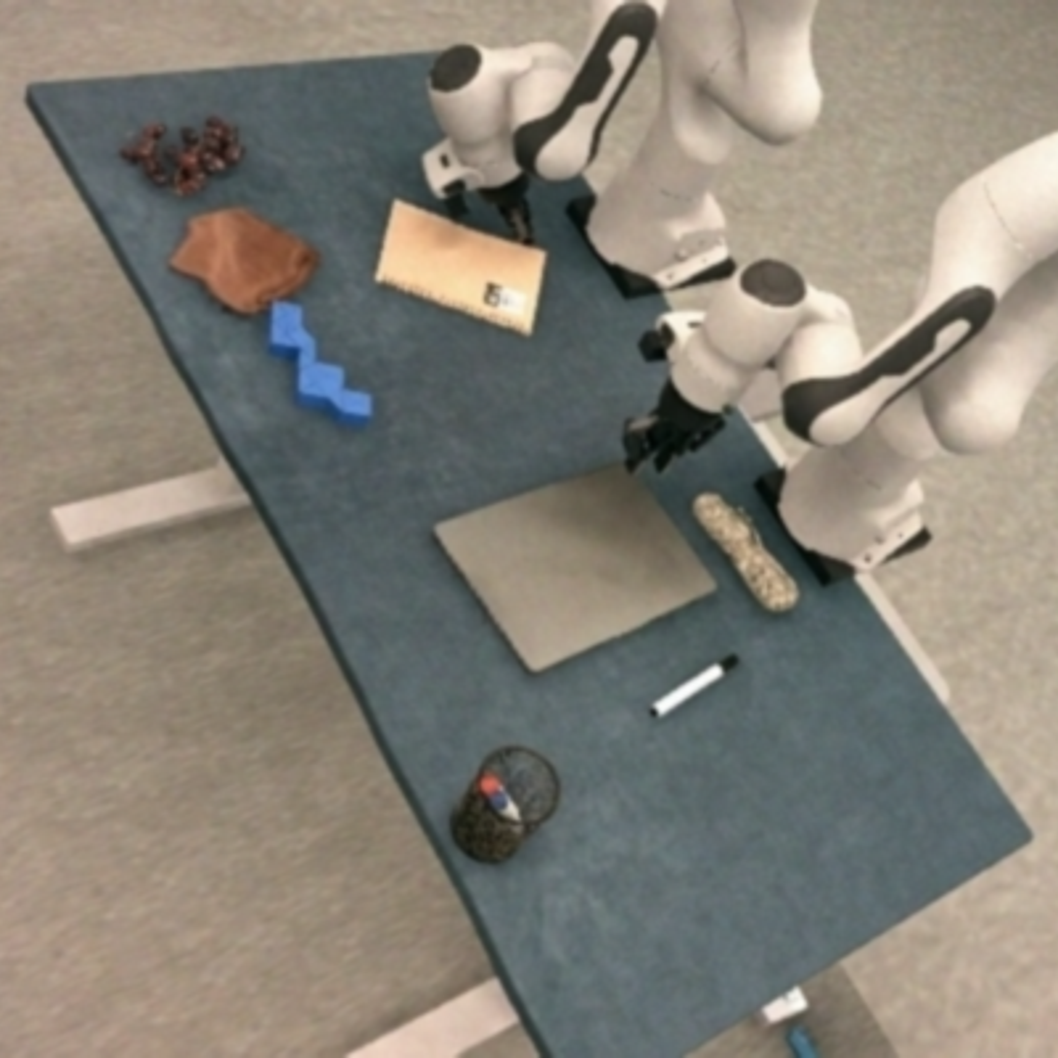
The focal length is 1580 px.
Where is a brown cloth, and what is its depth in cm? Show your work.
Location: (265, 271)
Opposite edges: (187, 222), (294, 293)
Size in the image = sqrt((294 - 187)^2 + (293 - 222)^2) = 128 px
Physical size ≈ 15.6 cm
Distance = focal length * physical size / size in the image = 1580 * 15.6 / 128 = 192.6 cm
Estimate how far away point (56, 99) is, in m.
1.982
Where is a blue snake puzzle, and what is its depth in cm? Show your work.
Location: (284, 337)
Opposite edges: (267, 317), (352, 425)
Size in the image = sqrt((352 - 267)^2 + (425 - 317)^2) = 137 px
Physical size ≈ 17.1 cm
Distance = focal length * physical size / size in the image = 1580 * 17.1 / 137 = 197.2 cm
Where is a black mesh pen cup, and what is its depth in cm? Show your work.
Location: (472, 823)
Opposite edges: (457, 847), (546, 759)
Size in the image = sqrt((546 - 457)^2 + (847 - 759)^2) = 125 px
Physical size ≈ 13.0 cm
Distance = focal length * physical size / size in the image = 1580 * 13.0 / 125 = 164.3 cm
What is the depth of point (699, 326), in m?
1.742
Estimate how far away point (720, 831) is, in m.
1.780
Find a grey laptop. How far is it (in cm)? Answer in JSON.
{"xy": [577, 538], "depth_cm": 191.4}
